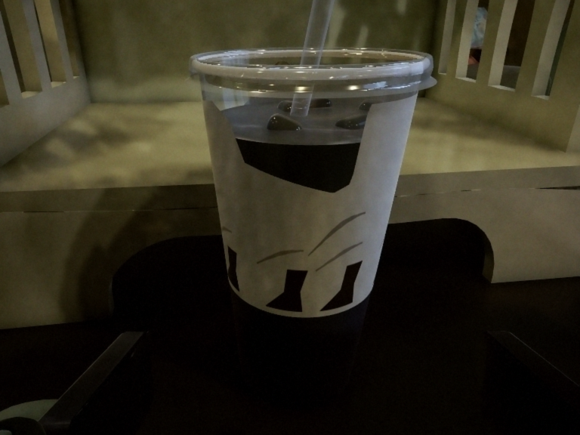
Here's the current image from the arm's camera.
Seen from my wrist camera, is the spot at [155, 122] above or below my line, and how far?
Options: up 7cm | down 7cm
up 7cm
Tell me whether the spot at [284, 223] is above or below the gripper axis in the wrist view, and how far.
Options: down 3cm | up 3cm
up 3cm
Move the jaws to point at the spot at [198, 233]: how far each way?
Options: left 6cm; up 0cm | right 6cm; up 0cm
left 6cm; up 0cm
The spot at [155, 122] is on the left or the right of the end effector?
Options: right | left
left
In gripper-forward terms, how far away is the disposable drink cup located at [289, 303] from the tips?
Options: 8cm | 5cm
5cm
